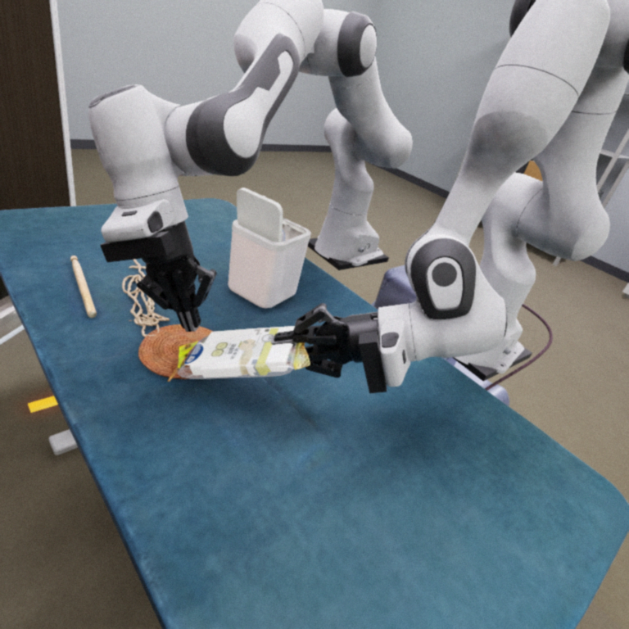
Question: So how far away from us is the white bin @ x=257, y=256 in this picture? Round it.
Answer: 93 centimeters.

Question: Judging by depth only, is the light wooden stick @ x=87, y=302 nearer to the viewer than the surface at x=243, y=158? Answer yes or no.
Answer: No.

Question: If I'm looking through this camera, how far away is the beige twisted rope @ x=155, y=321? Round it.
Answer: 87 centimeters.

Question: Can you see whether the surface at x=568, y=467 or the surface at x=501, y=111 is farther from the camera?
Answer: The surface at x=568, y=467.

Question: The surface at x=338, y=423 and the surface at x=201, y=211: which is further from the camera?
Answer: The surface at x=201, y=211.

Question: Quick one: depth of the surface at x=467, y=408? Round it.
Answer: 85 centimeters.

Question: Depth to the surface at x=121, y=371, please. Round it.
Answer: 74 centimeters.

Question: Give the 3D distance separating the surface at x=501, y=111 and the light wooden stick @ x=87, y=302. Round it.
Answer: 78 centimeters.

